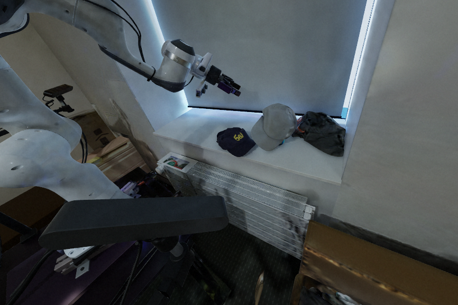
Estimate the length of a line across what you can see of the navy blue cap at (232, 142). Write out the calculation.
Actual size: about 15.5 cm
Edge pixels: (225, 150), (245, 130)
Apparent size = sqrt((245 - 225)^2 + (150 - 130)^2) = 28 px
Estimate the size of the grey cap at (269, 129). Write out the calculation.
Actual size: about 23.9 cm
Edge pixels: (256, 143), (291, 108)
Apparent size = sqrt((291 - 256)^2 + (143 - 108)^2) = 49 px
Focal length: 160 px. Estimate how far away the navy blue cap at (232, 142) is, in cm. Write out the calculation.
Distance = focal length * actual size / apparent size = 160 * 15.5 / 28 = 88.6 cm
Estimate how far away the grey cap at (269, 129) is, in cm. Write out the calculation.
Distance = focal length * actual size / apparent size = 160 * 23.9 / 49 = 78.0 cm
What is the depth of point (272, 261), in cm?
107.5
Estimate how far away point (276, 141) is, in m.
0.805
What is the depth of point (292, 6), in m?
0.717
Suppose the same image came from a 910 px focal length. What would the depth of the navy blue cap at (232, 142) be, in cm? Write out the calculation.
Distance = focal length * actual size / apparent size = 910 * 15.5 / 28 = 503.8 cm
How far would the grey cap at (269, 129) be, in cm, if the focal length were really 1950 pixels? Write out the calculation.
Distance = focal length * actual size / apparent size = 1950 * 23.9 / 49 = 951.1 cm
